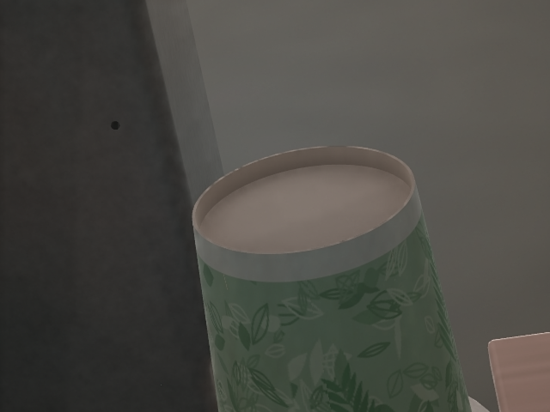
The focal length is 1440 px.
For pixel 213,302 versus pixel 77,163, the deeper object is pixel 77,163.
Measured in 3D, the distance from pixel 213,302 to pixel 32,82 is 28.3 centimeters.
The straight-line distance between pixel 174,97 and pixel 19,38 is 7.9 centimeters.
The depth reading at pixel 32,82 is 62.8 centimeters.
